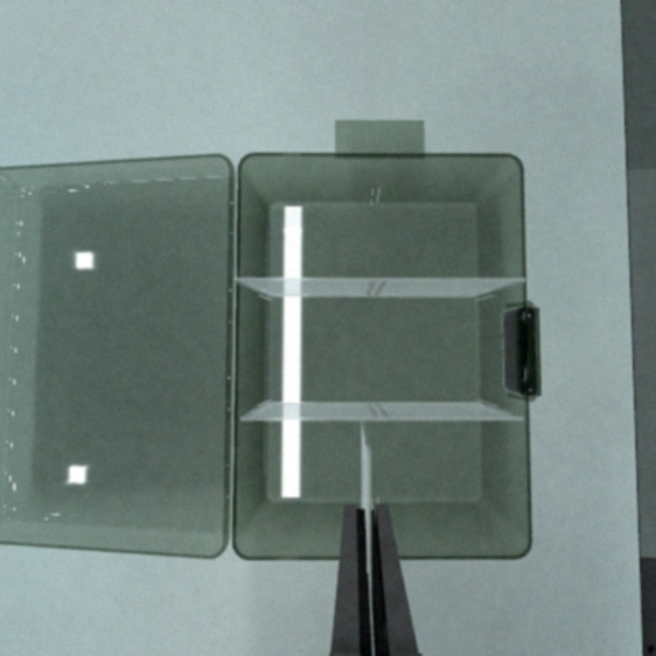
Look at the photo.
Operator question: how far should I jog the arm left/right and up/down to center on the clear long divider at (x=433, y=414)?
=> Right by 2.8cm and up by 2.6cm.
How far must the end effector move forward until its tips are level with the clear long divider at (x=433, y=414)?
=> Approximately 2.8cm.
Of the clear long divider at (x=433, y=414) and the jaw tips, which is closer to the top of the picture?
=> The clear long divider at (x=433, y=414).
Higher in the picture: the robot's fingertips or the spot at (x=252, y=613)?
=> The robot's fingertips.
